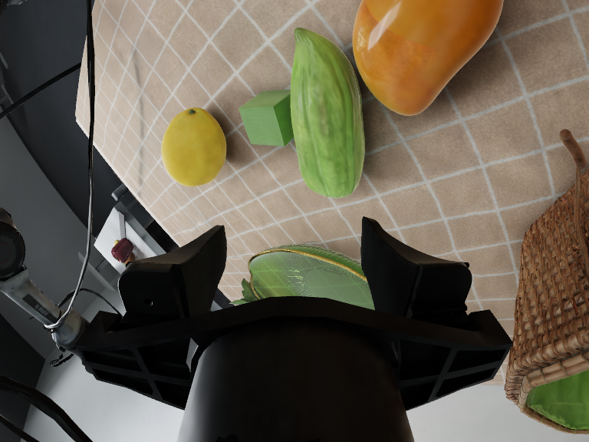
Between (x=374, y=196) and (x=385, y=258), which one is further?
(x=374, y=196)

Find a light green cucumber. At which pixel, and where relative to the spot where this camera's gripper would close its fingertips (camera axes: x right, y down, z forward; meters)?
[324, 102], offset (0.018, -0.081, 0.004)

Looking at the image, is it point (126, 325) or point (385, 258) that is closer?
point (126, 325)

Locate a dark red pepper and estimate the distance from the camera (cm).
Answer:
[123, 255], 89.2 cm

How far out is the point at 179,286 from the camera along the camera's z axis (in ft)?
0.308

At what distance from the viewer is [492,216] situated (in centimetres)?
20.2

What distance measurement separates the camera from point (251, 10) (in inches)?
7.47

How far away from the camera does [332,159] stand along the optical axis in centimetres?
19.8

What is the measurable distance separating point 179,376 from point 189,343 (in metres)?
0.014

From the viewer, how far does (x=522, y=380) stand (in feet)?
0.419

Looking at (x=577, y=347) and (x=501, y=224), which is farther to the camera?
(x=501, y=224)

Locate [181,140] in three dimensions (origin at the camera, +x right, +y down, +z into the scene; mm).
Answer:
(-102, -73, 255)

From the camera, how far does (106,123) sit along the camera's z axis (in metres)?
0.424

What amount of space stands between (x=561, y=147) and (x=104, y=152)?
2.185 feet

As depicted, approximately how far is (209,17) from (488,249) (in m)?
0.309

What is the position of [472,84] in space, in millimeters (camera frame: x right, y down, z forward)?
(109, -83, 151)

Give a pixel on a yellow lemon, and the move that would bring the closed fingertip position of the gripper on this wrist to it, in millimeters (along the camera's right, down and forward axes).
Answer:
(188, 137), offset (-95, -87, 91)

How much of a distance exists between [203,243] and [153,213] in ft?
1.668

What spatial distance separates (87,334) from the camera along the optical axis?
0.081m

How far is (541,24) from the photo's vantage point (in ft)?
0.337
